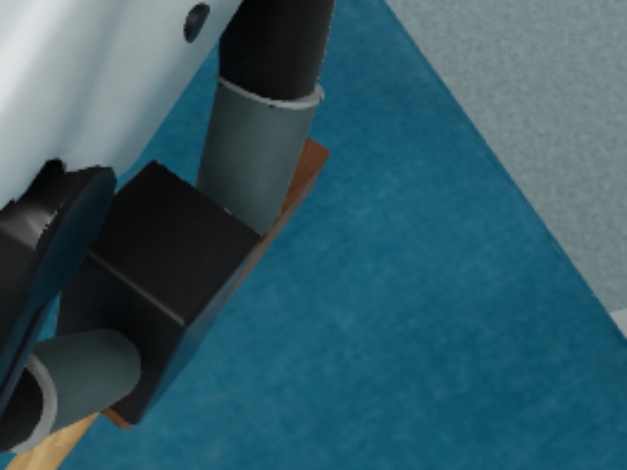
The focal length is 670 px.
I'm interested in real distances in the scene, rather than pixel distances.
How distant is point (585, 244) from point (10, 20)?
1234mm

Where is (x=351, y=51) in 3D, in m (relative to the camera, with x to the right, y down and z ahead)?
(0.017, -0.098, 0.368)

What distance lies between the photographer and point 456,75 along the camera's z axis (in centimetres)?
125.0

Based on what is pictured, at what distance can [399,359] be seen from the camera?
0.324 meters

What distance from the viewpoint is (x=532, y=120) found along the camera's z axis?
1253 millimetres

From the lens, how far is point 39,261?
0.062 meters

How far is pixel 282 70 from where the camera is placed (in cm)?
12.3

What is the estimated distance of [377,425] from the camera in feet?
1.025

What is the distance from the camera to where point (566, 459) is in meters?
0.327

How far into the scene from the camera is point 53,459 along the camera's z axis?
5.67 inches

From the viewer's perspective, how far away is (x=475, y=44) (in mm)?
1278

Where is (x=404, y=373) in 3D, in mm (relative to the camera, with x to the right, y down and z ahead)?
(39, 64, 322)

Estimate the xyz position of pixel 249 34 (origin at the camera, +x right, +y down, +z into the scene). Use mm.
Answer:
(-12, -36, 121)
